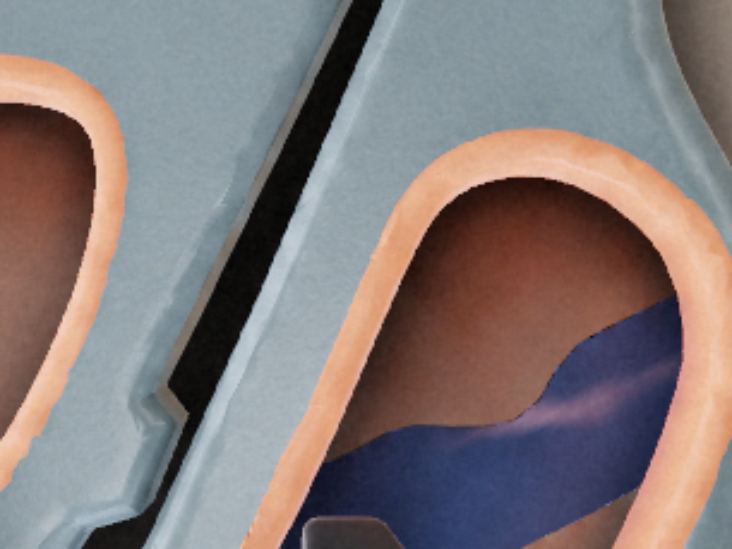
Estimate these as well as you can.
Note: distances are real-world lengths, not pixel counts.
Input: Now find how far the spot at 106,327 is from the spot at 250,5. Reply in plain English.
Output: Around 2.2 cm.
Input: depth from camera for the spot at 106,327
Reply in plain English.
Output: 10.4 cm.
Input: From this vantage point, how far off is the spot at 150,135? Reply in plain English.
Output: About 10.4 cm.
Input: i need the depth for the spot at 430,365
Reply in plain English.
Output: It's 11.5 cm away.
Input: What's the spatial distance between the spot at 330,281 and the spot at 541,408? Reply in plain English.
Output: Roughly 2.0 cm in a straight line.
Input: Camera-to-spot at 164,284 range? Reply in plain English.
Output: Looks like 10.4 cm.
